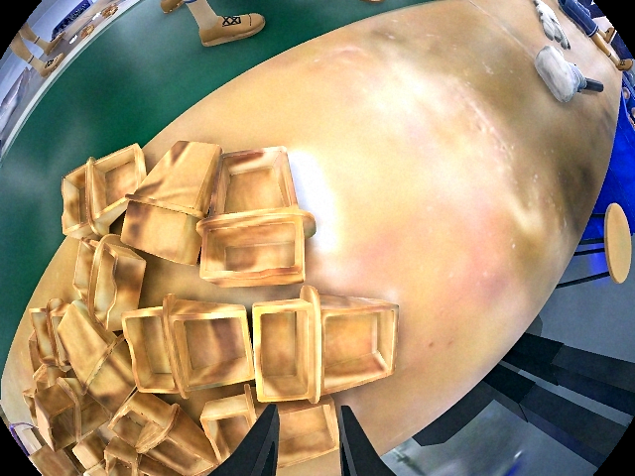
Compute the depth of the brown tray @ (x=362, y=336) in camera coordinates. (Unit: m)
0.155m
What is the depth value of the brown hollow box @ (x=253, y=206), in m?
0.165m
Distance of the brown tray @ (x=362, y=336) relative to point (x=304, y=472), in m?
0.141m
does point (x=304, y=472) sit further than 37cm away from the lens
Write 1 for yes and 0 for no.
0
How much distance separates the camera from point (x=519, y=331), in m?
0.160m
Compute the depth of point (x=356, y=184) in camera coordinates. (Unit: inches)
6.8in
